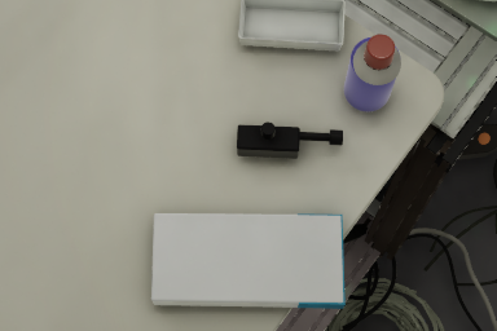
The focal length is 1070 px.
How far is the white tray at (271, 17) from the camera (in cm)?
129.4
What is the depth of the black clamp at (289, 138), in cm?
130.4
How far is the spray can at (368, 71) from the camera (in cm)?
122.6
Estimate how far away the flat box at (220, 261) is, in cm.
119.3
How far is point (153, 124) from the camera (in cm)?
129.2
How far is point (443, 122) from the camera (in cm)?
135.5
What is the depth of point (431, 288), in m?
2.025
